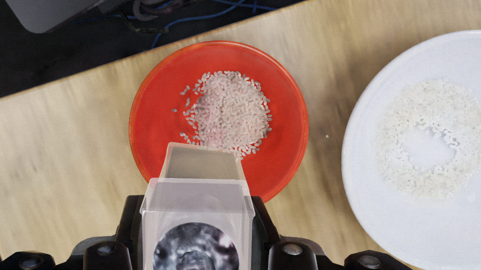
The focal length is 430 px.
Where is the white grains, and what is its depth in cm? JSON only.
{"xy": [258, 125], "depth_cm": 29.7}
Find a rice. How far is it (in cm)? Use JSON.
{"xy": [382, 140], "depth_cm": 31.2}
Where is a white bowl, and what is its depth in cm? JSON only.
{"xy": [410, 231], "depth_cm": 29.8}
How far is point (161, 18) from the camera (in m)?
1.086
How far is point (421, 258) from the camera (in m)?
0.281
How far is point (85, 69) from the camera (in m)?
1.102
